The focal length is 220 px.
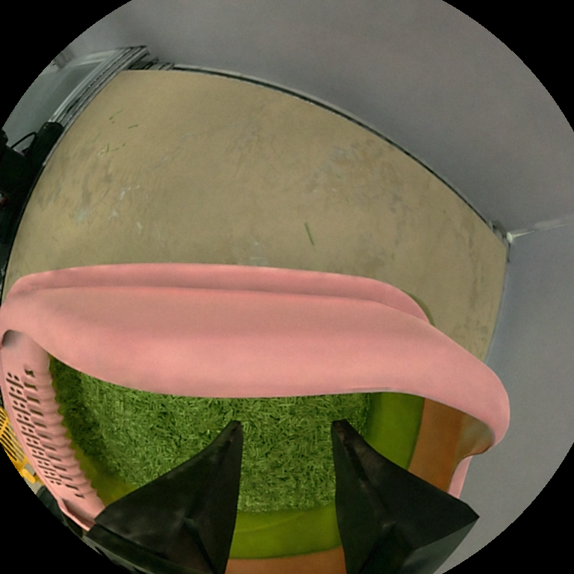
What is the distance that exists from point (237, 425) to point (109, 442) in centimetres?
21.2

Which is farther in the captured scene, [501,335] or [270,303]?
[501,335]

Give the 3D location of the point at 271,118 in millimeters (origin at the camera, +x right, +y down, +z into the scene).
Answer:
(-17, -182, 196)

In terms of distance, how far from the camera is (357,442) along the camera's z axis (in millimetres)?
70

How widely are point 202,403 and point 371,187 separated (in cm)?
25.6

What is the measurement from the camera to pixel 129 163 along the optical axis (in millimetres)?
174

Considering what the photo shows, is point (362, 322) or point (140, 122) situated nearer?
point (362, 322)

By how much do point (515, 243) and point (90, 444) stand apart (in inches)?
28.03

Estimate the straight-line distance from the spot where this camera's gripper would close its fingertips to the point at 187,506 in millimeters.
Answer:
68

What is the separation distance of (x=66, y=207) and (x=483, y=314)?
0.554 m

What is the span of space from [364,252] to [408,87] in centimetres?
22.0

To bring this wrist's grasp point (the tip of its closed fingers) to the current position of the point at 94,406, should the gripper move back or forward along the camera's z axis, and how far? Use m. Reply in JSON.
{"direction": "forward", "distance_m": 0.053}

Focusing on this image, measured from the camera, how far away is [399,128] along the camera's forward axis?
0.769 feet

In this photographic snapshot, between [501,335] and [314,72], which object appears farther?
[501,335]

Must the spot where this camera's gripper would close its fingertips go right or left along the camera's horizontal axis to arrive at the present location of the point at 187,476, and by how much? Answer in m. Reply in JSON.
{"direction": "left", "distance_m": 0.032}

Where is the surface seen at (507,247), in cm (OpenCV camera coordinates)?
(40.0, -7.3, 26.4)

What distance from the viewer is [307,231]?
0.197m

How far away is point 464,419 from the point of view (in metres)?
0.072

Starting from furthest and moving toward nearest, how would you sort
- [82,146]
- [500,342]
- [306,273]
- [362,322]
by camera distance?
[500,342] > [82,146] > [306,273] > [362,322]

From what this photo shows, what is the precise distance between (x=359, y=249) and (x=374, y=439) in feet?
0.611

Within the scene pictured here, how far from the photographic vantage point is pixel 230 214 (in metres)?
0.188

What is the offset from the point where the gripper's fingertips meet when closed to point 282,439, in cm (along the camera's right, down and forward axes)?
(-0.5, 5.4, 7.1)

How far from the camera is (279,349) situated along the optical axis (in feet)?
0.158

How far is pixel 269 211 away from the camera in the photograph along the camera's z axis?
0.193 metres

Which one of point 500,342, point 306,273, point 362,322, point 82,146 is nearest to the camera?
point 362,322

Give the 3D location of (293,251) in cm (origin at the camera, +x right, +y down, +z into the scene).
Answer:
(0.6, -3.1, 19.4)

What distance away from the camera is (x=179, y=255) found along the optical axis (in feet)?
0.595
